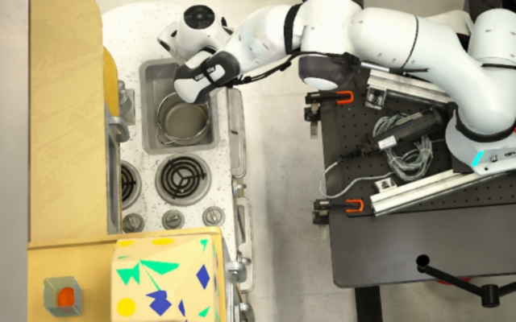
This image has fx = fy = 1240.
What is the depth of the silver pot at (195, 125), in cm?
319.5
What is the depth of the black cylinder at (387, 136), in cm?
270.8
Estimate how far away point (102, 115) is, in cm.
256.1
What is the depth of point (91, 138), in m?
2.544
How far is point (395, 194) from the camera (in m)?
2.700
